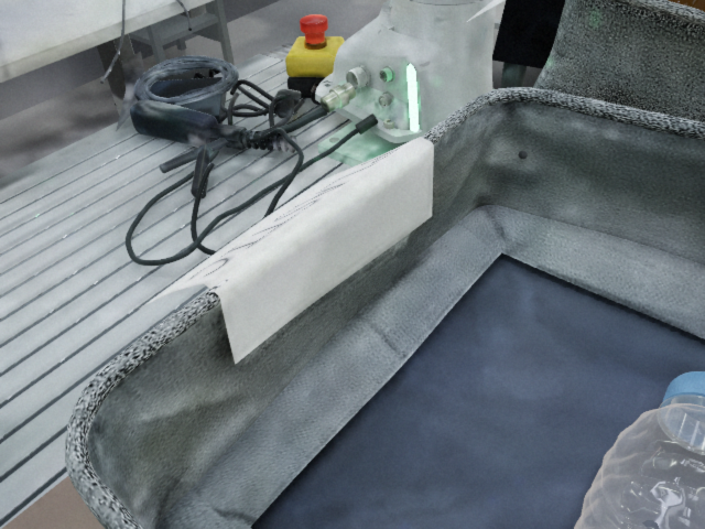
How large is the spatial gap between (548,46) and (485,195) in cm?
137.5

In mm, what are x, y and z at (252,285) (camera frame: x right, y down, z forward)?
(-36, 8, 213)

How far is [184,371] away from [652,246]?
249mm

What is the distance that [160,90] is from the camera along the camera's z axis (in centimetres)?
79.7

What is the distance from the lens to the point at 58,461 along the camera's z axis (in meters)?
0.418

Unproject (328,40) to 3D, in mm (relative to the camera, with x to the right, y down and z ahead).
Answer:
(-33, -314, 826)

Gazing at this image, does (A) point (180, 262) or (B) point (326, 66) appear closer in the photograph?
(A) point (180, 262)

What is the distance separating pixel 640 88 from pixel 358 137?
378mm

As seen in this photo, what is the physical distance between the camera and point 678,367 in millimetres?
279

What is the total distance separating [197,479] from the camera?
0.235m

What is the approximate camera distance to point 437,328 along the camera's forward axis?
0.996 ft

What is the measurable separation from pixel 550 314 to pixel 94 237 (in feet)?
1.580

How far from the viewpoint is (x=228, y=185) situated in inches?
26.45

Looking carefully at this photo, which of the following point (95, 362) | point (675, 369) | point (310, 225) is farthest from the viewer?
point (95, 362)

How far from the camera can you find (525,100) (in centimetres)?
31.7

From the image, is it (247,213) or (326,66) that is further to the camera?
(326,66)

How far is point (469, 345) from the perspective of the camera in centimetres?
29.5

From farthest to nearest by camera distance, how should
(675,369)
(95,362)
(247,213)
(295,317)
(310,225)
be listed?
(247,213) > (95,362) > (675,369) > (295,317) > (310,225)

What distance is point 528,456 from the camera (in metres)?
0.247

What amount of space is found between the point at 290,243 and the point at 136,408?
7.8 cm

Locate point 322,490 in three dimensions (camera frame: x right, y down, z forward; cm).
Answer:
(-1.2, 9.3, 24.3)

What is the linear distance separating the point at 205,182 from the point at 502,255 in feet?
1.295

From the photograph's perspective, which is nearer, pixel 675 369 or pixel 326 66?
pixel 675 369
